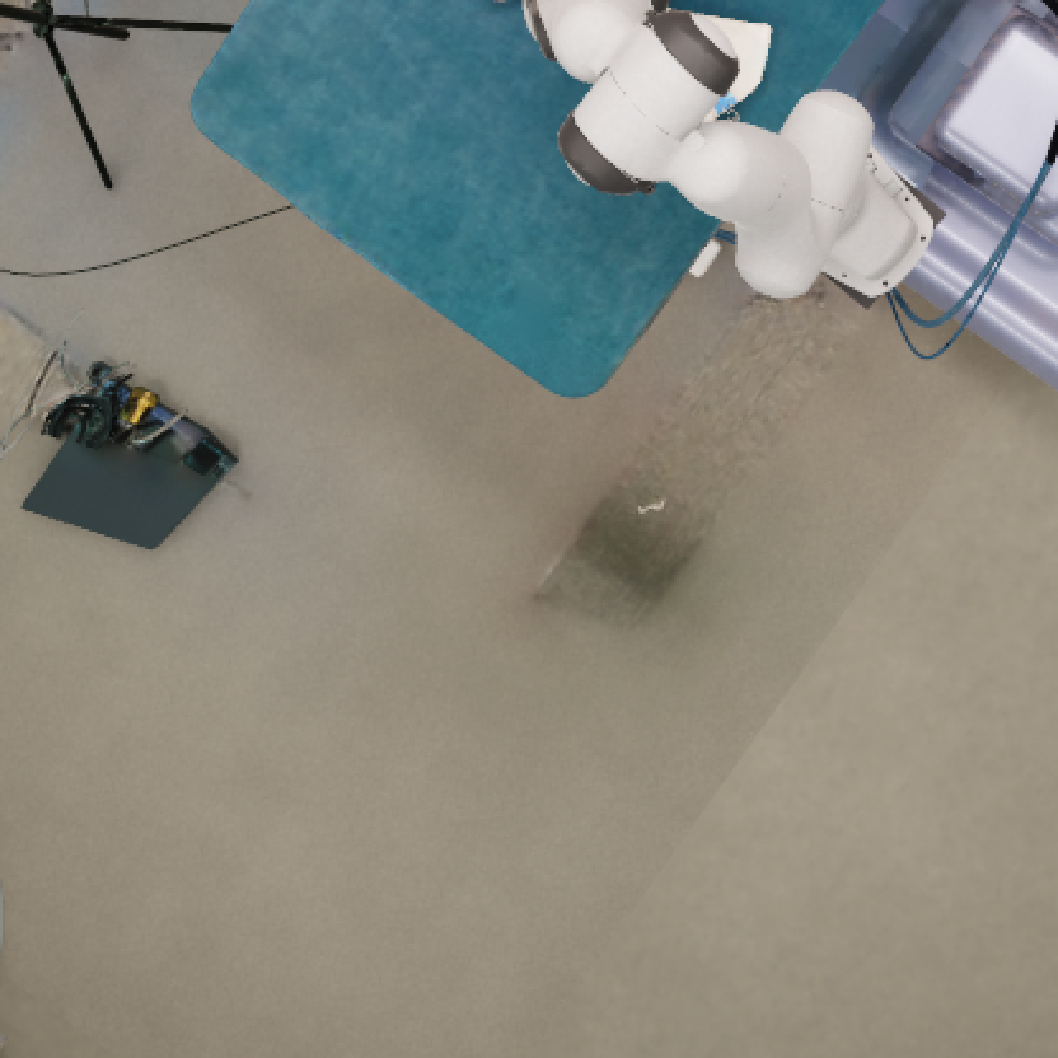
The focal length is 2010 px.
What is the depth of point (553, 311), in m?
2.798
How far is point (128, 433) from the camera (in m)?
3.587
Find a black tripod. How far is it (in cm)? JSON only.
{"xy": [44, 29], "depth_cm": 319.7}
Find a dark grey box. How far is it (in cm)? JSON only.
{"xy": [153, 492], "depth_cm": 358.9}
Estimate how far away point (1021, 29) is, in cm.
269.3
